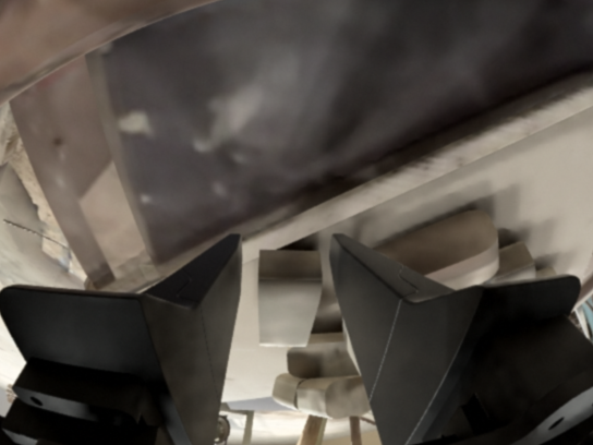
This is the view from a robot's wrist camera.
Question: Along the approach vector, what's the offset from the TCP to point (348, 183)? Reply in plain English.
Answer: Roughly 0.6 inches.

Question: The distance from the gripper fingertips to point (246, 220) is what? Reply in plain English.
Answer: About 1.2 inches from point (246, 220).

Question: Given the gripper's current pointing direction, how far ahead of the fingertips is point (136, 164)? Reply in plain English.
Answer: Point (136, 164): 0.6 inches.

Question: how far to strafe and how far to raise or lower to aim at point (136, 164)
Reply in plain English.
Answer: 2.2 inches left and 1.2 inches up in the gripper's frame.

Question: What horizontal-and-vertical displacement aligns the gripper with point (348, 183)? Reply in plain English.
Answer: Move 1.0 inches right and 0.7 inches up.

